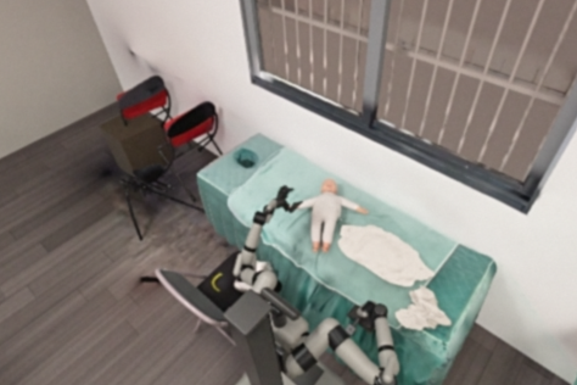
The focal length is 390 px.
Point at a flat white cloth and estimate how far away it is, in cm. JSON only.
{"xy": [377, 246], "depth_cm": 209.2}
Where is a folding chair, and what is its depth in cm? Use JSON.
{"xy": [202, 297], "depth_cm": 187.3}
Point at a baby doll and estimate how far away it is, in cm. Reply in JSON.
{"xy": [331, 208], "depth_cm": 218.8}
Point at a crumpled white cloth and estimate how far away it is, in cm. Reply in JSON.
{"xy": [426, 305], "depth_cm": 180.1}
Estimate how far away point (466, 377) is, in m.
2.229
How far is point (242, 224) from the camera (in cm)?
243.1
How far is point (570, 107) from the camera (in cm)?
145.4
